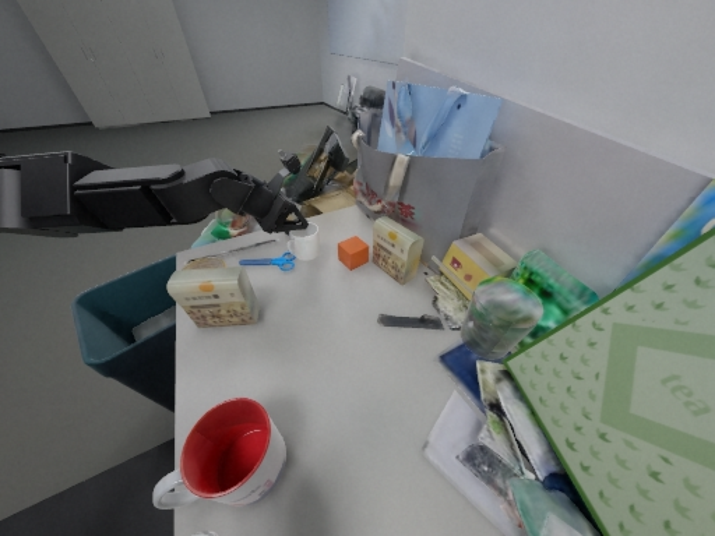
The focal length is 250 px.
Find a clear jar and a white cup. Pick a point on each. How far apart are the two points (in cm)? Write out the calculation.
Clear jar: pixel (504, 323), depth ≈ 34.2 cm
White cup: pixel (309, 243), depth ≈ 50.5 cm
Offset in the image plane ≈ 32.0 cm
Depth offset = 50.5 - 34.2 = 16.3 cm
Distance = √(offset in the image plane² + depth offset²) = √(32.0² + 16.3²) = 35.9 cm
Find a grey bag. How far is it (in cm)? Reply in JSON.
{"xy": [395, 191], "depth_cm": 46.7}
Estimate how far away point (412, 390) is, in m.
0.38
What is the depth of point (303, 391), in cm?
37.5
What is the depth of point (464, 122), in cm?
44.2
